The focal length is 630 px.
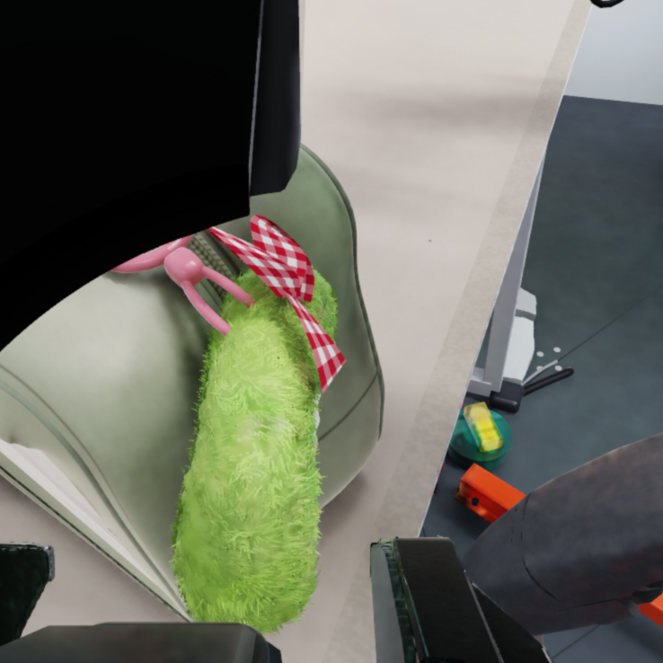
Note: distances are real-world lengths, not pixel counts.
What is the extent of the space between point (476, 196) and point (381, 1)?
356 mm

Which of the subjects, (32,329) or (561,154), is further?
(561,154)

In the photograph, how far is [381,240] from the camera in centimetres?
37.6

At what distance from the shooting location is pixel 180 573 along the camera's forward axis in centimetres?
10.5

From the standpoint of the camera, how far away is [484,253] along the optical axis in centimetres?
36.0

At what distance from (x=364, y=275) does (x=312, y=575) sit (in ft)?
0.847

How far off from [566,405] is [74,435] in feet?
3.972

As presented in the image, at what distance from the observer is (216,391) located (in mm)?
106

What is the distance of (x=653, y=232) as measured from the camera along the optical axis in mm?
1557

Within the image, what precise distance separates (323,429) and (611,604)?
0.362m

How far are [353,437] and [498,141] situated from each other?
0.306m

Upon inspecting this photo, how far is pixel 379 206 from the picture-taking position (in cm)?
40.0

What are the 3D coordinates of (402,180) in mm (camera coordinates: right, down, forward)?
(46, -100, 418)

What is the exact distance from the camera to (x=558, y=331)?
1351mm

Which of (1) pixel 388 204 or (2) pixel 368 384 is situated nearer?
(2) pixel 368 384

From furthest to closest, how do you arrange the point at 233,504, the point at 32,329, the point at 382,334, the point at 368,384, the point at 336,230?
the point at 382,334, the point at 368,384, the point at 336,230, the point at 32,329, the point at 233,504

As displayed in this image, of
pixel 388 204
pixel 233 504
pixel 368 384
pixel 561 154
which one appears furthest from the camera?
pixel 561 154

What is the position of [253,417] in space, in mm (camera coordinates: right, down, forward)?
(-13, 14, 103)

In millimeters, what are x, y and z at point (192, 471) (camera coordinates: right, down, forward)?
(-23, 23, 104)

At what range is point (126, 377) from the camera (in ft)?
0.397

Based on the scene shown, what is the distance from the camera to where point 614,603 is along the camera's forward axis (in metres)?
0.445

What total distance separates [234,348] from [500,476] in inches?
42.93

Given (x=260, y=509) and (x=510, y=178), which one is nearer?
(x=260, y=509)
